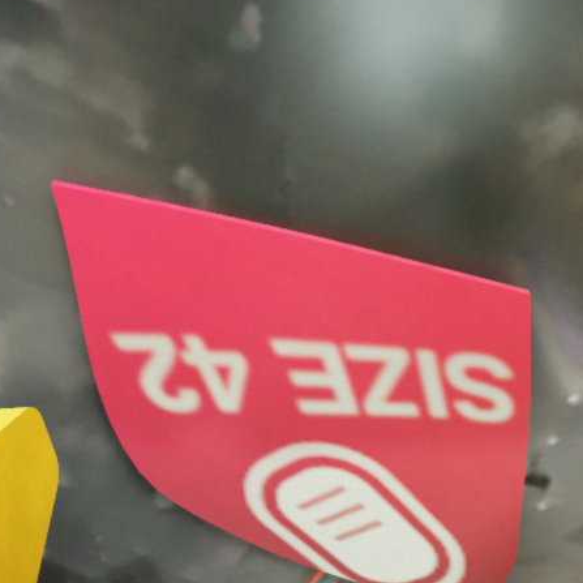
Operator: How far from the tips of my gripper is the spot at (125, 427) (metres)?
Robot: 0.044 m
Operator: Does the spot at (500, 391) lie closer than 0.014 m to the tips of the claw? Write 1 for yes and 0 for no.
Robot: 0
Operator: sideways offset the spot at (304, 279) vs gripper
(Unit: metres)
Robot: 0.007 m to the left
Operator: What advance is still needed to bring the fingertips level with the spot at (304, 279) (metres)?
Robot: 0.016 m
